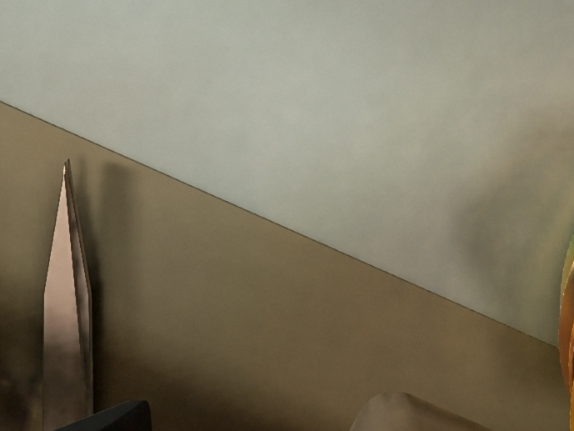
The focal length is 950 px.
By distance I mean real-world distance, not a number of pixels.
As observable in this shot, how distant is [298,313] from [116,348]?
0.172 ft

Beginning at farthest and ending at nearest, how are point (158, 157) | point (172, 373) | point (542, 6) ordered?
point (172, 373), point (158, 157), point (542, 6)

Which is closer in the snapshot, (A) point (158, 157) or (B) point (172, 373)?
(A) point (158, 157)

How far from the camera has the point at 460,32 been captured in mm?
228

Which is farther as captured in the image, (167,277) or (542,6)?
(167,277)

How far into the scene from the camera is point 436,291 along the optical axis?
0.254 m

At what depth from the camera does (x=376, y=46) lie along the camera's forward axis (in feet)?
0.758

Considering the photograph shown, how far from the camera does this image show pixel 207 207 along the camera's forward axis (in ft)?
0.820

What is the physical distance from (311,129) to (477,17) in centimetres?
4.9

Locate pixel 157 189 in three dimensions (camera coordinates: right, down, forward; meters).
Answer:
(-0.033, -0.007, 0.249)

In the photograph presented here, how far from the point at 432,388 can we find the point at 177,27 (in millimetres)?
119

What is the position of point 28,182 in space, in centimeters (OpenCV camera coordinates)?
(-6.7, -0.8, 25.2)

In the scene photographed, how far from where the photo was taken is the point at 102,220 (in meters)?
0.254

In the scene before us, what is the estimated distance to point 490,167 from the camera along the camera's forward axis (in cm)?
23.9

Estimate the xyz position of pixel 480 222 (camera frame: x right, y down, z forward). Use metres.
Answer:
(0.050, 0.002, 0.245)

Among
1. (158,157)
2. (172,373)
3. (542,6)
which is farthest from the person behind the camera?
(172,373)

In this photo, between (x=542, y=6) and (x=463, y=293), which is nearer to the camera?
(x=542, y=6)

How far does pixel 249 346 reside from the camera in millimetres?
264

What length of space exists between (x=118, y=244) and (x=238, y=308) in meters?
0.036

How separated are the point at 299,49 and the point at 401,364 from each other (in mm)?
91

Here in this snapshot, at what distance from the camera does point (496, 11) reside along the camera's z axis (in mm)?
225

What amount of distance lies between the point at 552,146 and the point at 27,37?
13.2 cm

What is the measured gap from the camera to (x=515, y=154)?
23.8 cm
